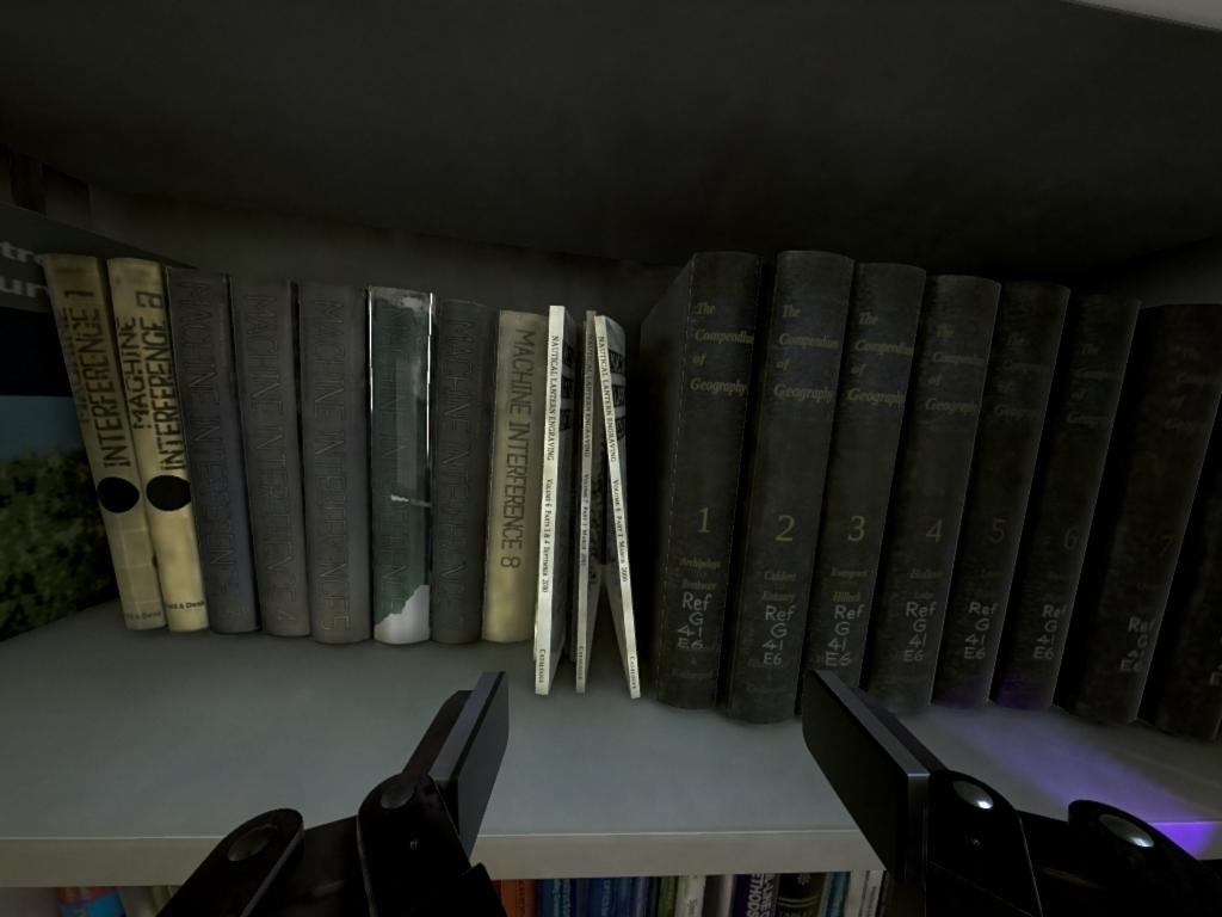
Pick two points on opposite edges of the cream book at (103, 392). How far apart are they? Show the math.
Actual span ≈ 25.1 cm
Opposite edges: (72, 254), (156, 629)
Span in pixels = √((156 − 72)² + (629 − 254)²) = 384 px
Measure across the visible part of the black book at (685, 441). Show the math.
Actual span ≈ 28.1 cm
Opposite edges: (658, 702), (706, 252)
Span in pixels = √((706 − 658)² + (702 − 252)²) = 453 px
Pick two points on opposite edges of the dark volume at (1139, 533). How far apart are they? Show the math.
Actual span ≈ 28.1 cm
Opposite edges: (1098, 721), (1190, 303)
Span in pixels = √((1190 − 1098)² + (721 − 303)²) = 428 px
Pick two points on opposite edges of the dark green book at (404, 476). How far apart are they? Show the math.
Actual span ≈ 25.5 cm
Opposite edges: (404, 288), (404, 645)
Span in pixels = 645 − 288 = 357 px
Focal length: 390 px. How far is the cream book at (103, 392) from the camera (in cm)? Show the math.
Depth = focal length × actual span / span in pixels = 390 × 25.1 / 384 = 25.5 cm
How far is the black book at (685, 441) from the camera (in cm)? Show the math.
Depth = focal length × actual span / span in pixels = 390 × 28.1 / 453 = 24.2 cm
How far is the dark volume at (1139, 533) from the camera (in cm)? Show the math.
Depth = focal length × actual span / span in pixels = 390 × 28.1 / 428 = 25.6 cm
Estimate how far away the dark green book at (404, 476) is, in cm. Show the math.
Depth = focal length × actual span / span in pixels = 390 × 25.5 / 357 = 27.9 cm
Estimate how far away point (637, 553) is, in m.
0.358
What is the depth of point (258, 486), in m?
0.272
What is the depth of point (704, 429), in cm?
23.0
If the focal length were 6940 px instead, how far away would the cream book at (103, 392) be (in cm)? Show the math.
Depth = focal length × actual span / span in pixels = 6940 × 25.1 / 384 = 453.6 cm
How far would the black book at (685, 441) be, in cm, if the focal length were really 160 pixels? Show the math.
Depth = focal length × actual span / span in pixels = 160 × 28.1 / 453 = 9.9 cm
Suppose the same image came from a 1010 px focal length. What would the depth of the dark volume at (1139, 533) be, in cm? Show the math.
Depth = focal length × actual span / span in pixels = 1010 × 28.1 / 428 = 66.3 cm
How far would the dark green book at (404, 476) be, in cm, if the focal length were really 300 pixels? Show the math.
Depth = focal length × actual span / span in pixels = 300 × 25.5 / 357 = 21.4 cm
